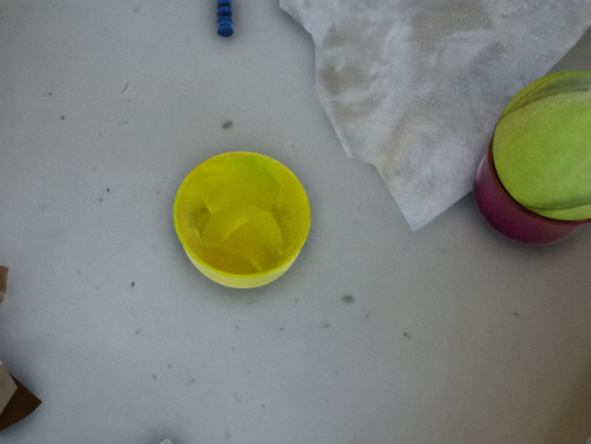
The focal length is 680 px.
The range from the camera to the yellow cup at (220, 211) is 316 millimetres.
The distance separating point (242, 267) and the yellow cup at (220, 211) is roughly 30 millimetres.
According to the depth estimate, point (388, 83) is 342 millimetres from the camera.
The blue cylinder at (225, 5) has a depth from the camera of 357 millimetres.
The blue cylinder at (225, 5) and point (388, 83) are 96 millimetres apart.
